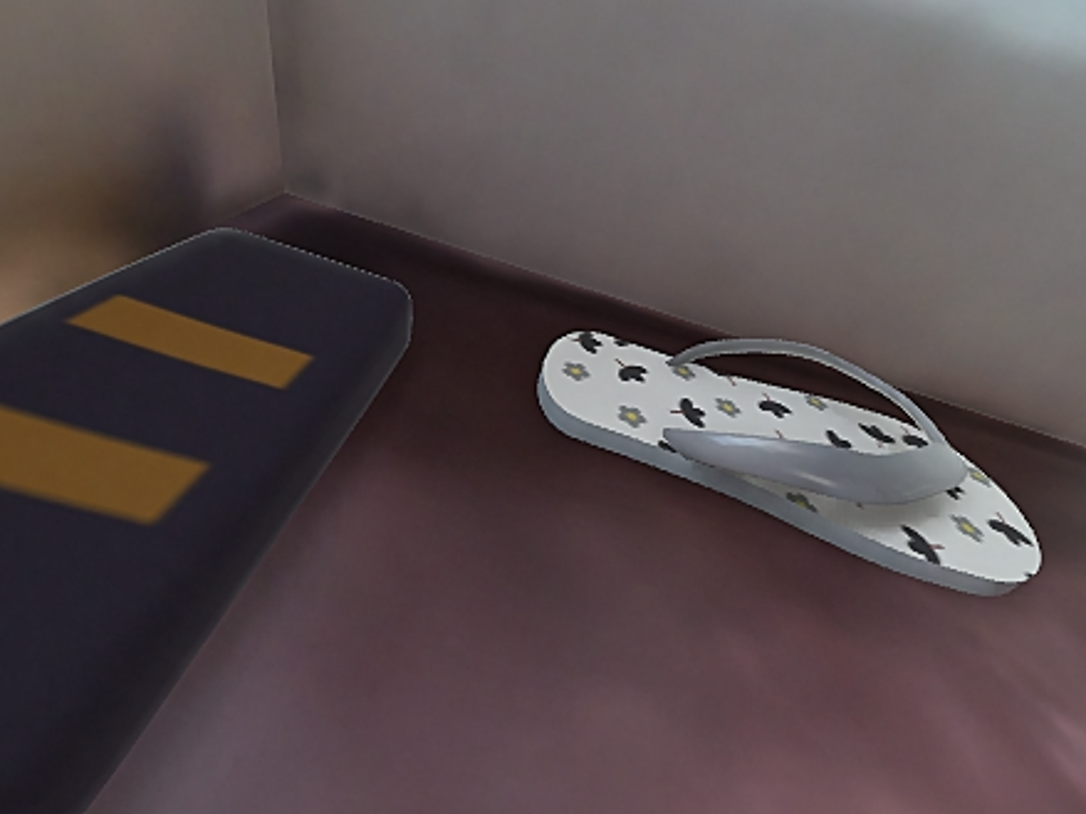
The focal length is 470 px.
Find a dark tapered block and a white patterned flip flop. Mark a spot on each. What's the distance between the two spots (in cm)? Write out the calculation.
Dark tapered block: pixel (68, 451), depth ≈ 10.1 cm
White patterned flip flop: pixel (617, 387), depth ≈ 22.0 cm
Difference in the image plane ≈ 12.9 cm
Depth difference = 22.0 − 10.1 = 11.9 cm
Straight-line distance = √(difference in the image plane² + depth difference²) = √(12.9² + 11.9²) = 17.6 cm
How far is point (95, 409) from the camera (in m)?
0.11
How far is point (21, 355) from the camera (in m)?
0.11
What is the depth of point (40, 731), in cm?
7.2
